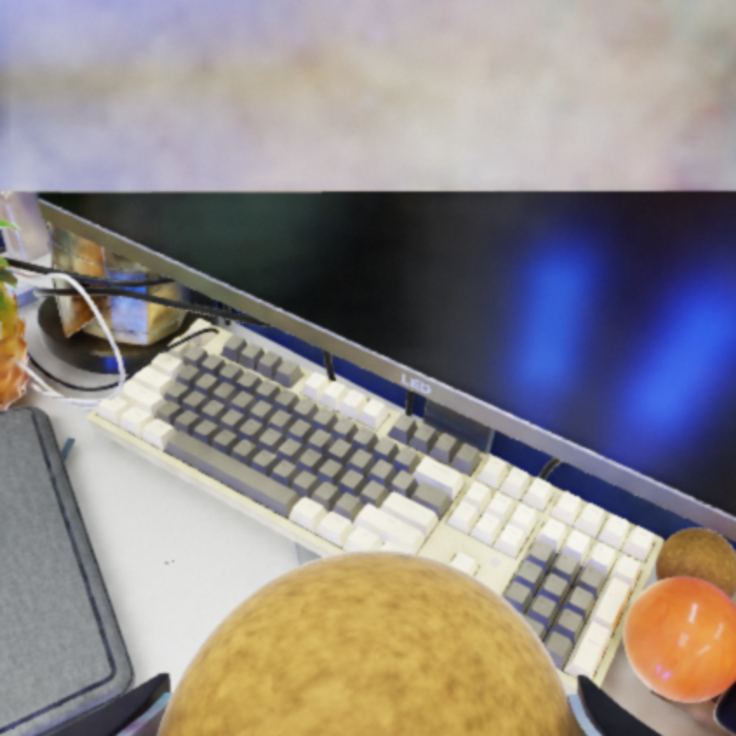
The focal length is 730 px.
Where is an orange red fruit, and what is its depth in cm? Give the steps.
Position in the image: (669, 642)
Opposite edges: (643, 682), (728, 596)
Size in the image = √((728 - 643)² + (682 - 596)²) = 121 px
Real size ≈ 7.5 cm
Distance from the camera = focal length · real size / size in the image = 730 · 7.5 / 121 = 45.2 cm
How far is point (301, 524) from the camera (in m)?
0.53
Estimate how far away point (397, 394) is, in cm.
67.2
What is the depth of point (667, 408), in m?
0.37
